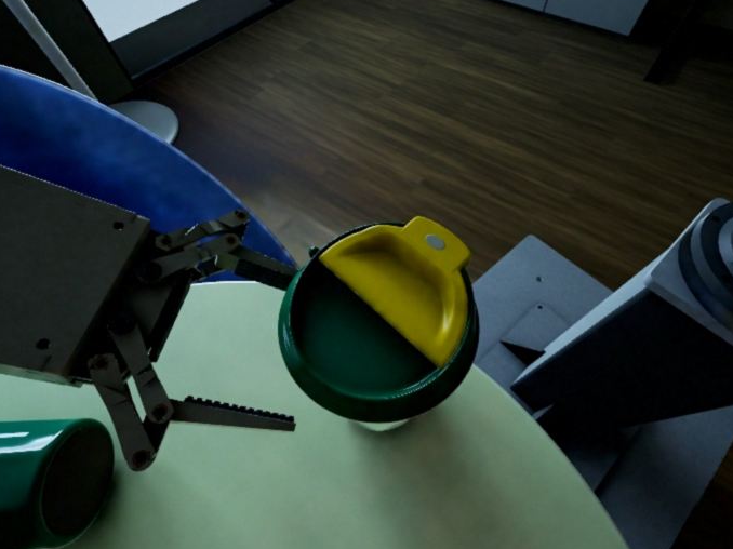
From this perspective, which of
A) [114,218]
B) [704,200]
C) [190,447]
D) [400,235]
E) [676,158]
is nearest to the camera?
[400,235]

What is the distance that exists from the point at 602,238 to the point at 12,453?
54.68 inches

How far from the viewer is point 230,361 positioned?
0.274m

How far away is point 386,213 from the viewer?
4.038ft

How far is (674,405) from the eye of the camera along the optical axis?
346 millimetres

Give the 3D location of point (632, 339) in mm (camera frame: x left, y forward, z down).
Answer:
(-268, 339, 65)

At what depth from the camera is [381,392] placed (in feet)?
0.432

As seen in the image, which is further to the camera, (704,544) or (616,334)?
(704,544)

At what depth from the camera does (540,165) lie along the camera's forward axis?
52.18 inches

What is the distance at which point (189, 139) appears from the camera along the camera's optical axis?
1472 millimetres

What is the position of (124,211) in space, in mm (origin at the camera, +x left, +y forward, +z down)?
(121, 177, -32)

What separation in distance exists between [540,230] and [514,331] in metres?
0.636

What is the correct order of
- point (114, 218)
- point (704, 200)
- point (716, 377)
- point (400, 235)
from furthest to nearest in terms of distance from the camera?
point (704, 200), point (716, 377), point (114, 218), point (400, 235)

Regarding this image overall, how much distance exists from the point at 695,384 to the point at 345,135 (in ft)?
4.555

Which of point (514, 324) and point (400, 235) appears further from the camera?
point (514, 324)

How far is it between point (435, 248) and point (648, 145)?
172.5cm

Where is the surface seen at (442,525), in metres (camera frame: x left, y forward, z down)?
(-0.048, 0.215, 0.158)

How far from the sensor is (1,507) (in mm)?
173

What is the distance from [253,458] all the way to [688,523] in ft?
3.392

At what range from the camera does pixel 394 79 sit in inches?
65.03

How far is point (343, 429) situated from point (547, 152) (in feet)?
4.809

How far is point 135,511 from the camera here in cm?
22.6

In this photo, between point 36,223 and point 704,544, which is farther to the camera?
point 704,544
